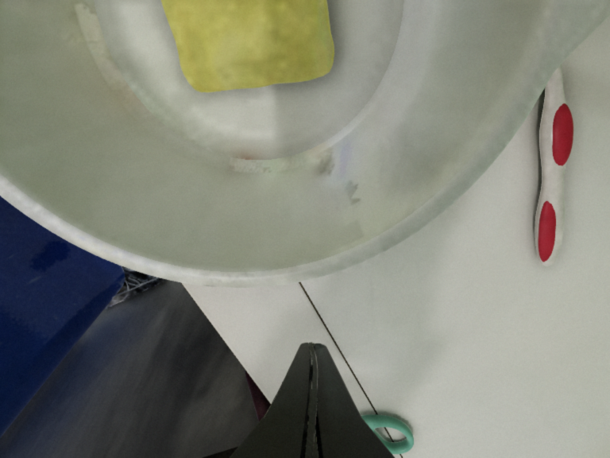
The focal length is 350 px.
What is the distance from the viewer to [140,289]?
0.700 meters

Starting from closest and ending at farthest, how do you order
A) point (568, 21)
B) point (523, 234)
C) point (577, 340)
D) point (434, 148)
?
point (568, 21) < point (434, 148) < point (523, 234) < point (577, 340)

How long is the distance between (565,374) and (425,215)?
23.9 cm

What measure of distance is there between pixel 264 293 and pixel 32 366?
40.7 cm

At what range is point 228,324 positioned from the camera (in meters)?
0.246

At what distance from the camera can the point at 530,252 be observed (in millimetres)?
219

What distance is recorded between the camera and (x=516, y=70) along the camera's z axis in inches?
4.20

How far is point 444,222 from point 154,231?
6.36 inches

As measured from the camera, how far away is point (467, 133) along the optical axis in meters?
0.119

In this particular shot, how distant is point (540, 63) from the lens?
0.333 ft

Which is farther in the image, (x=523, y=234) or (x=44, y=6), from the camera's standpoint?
(x=523, y=234)

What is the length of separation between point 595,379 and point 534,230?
5.90 inches

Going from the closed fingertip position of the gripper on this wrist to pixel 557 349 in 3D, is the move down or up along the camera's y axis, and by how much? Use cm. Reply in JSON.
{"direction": "down", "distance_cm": 5.0}

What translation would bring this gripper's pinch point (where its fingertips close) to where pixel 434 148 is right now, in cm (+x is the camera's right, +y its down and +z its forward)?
(4.8, -6.8, 3.5)

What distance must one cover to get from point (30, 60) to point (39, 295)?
47.5cm

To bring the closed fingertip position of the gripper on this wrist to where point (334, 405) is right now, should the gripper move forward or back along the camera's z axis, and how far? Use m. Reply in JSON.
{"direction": "back", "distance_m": 0.031}

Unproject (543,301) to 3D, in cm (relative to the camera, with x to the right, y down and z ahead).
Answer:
(16.2, 4.9, 23.5)

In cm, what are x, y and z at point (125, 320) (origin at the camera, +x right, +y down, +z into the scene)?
(-32.6, 16.6, 63.3)

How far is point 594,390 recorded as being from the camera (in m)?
0.271

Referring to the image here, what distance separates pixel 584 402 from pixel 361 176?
0.923 feet

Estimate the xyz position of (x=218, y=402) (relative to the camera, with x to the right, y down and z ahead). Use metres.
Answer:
(-0.092, 0.186, 0.371)

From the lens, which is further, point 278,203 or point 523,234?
point 523,234

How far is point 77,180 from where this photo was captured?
138mm

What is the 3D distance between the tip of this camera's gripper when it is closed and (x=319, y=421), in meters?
0.036

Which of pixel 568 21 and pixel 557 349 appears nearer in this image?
pixel 568 21

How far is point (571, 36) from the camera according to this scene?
9.8cm

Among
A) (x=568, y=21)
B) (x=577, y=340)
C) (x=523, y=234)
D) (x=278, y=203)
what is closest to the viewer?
(x=568, y=21)
